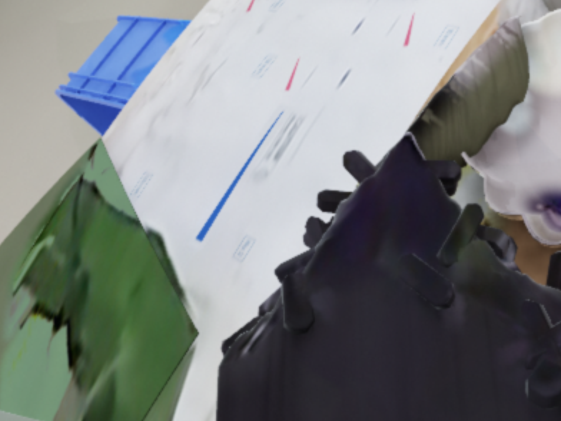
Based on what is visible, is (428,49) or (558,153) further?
(428,49)

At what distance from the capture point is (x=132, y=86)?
4.007 feet

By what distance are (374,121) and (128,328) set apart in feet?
1.108

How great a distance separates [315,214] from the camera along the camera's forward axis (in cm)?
55.1

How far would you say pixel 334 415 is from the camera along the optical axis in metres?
0.317

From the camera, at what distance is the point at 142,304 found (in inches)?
23.18

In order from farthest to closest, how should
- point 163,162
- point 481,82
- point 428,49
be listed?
point 163,162 → point 428,49 → point 481,82

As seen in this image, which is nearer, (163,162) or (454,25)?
(454,25)

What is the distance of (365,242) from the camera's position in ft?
1.109

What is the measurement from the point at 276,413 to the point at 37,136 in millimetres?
2087

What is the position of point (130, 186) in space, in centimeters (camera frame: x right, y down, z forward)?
(-18.3, -2.9, 67.8)

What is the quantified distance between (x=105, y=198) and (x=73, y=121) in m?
1.524

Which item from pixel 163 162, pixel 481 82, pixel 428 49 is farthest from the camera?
pixel 163 162

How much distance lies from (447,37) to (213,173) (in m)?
0.299

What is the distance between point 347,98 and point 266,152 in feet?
0.342

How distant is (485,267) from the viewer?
30.4cm

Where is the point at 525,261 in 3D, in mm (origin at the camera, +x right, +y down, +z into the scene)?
(184, 38, 397)

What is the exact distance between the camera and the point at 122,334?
0.583 m

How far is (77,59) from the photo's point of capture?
226.2 cm

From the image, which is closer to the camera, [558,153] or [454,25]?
[558,153]

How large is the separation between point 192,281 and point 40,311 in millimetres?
225

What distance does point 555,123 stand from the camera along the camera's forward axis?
43.4 centimetres

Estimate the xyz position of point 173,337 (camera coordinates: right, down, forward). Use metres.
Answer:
(-0.109, 0.125, 0.554)
